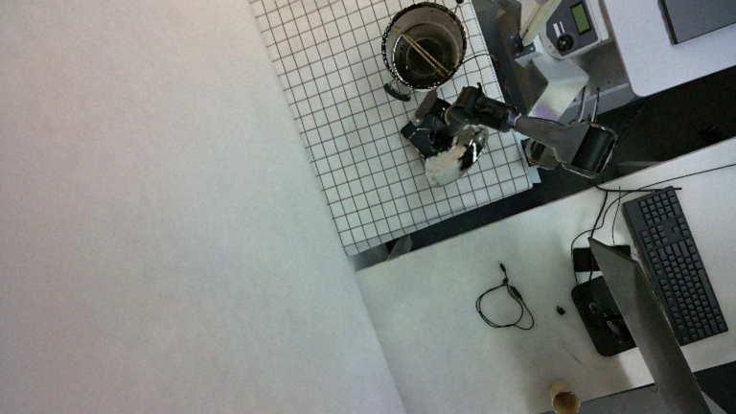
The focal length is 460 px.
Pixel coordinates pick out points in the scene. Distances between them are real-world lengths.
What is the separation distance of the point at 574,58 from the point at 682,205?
51.3 centimetres

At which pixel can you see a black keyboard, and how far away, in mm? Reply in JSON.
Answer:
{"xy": [670, 264], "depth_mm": 1273}

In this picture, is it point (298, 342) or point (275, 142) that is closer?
point (298, 342)

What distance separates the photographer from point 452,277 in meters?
1.392

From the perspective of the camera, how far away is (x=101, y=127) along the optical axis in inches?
22.71

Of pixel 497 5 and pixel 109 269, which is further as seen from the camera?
pixel 497 5

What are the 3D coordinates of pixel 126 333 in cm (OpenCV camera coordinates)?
(-26.5, 13.8, 50.1)

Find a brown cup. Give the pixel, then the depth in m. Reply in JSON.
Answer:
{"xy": [560, 395], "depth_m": 1.370}

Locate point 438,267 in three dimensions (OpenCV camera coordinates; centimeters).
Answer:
(21.6, 18.6, 139.6)

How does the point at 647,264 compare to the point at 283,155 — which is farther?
the point at 647,264

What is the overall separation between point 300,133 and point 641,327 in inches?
41.01

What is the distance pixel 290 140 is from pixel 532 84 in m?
0.868

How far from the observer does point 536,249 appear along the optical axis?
4.409 feet

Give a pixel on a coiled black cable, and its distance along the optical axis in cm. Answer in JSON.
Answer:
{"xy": [505, 279], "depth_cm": 135.4}

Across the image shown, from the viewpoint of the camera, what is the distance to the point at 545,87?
136.8cm

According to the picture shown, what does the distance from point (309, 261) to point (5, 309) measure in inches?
29.25

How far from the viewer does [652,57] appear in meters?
1.186

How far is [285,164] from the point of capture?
1.192 meters

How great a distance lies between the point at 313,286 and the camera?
1.082 metres

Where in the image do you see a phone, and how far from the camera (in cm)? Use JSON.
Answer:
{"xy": [582, 256], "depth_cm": 131.6}

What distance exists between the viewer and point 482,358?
1403mm

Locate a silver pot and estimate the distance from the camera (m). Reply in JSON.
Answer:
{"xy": [445, 48], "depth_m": 1.325}
